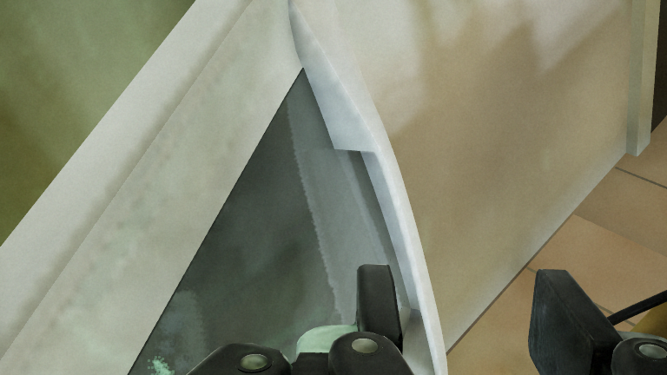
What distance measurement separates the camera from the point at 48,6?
25.44 inches

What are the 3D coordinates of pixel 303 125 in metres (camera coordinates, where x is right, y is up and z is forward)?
(-0.010, 0.021, 0.247)

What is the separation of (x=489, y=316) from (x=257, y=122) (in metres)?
1.404

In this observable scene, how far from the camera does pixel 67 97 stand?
693mm

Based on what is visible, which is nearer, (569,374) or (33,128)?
(569,374)

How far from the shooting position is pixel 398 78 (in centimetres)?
105.0

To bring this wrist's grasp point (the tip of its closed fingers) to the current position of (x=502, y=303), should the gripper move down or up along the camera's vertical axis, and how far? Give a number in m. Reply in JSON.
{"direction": "down", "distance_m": 0.221}

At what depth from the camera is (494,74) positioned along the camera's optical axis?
122.2cm

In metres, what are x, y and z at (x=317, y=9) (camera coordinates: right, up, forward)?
(-0.005, 0.058, 0.240)

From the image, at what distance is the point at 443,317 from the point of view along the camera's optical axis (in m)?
1.445

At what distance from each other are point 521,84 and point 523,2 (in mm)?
159

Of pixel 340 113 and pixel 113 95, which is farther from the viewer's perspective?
pixel 113 95

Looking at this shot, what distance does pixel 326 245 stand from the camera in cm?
26.6

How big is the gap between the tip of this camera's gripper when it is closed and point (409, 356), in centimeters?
18.8

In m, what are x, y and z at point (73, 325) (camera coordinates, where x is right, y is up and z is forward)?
(-0.056, -0.030, 0.158)

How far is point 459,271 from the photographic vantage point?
4.647ft

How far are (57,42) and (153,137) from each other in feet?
1.772

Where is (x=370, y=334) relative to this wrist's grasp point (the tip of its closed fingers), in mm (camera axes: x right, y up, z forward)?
(-22, 2, -45)

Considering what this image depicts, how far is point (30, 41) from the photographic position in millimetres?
648

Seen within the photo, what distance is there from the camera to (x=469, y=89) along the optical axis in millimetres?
1188

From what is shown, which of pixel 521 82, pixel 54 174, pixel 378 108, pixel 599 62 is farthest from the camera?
pixel 599 62

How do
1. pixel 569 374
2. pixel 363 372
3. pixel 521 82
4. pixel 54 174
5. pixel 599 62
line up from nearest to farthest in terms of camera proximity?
pixel 363 372
pixel 569 374
pixel 54 174
pixel 521 82
pixel 599 62

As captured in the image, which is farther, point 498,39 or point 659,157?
point 659,157

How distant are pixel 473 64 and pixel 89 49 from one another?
2.180 feet

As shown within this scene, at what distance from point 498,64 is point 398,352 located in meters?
1.153

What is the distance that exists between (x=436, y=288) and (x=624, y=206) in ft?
1.852

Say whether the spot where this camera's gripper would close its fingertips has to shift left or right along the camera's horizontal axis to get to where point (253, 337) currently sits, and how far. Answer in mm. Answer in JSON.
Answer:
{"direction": "left", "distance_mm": 53}
